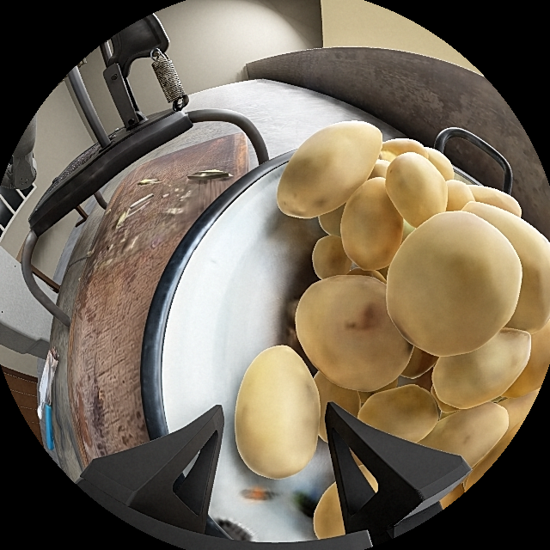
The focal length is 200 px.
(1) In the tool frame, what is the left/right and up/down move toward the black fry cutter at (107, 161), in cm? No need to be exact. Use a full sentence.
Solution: Aligning the claw with the black fry cutter at (107, 161) in the tool frame takes 16 centimetres left and 18 centimetres up.
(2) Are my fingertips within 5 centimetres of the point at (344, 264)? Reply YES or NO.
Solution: NO
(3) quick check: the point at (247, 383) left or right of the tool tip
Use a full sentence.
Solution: In the photo, the point at (247, 383) is found to the left of the gripper.
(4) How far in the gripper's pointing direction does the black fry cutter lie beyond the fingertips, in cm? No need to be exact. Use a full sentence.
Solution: In the pointing direction, the distance still to close between the jaws and the black fry cutter is 5 centimetres.
